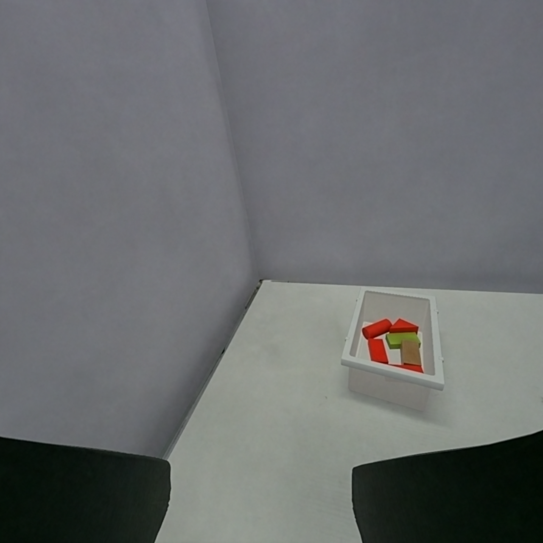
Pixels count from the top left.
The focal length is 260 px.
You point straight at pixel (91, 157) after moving 20 cm left and 17 cm up.
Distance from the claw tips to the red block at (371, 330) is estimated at 44 cm.
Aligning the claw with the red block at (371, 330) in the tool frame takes 18 cm right and 8 cm down.
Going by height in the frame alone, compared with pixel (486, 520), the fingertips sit higher.
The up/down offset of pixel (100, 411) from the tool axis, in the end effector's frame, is 13 cm down.
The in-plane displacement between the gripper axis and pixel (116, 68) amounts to 19 cm left and 29 cm up.
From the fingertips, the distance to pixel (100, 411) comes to 35 cm.
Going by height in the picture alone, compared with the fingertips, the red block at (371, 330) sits higher.
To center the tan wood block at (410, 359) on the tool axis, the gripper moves 22 cm right and 10 cm down.
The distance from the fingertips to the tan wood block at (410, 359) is 41 cm.
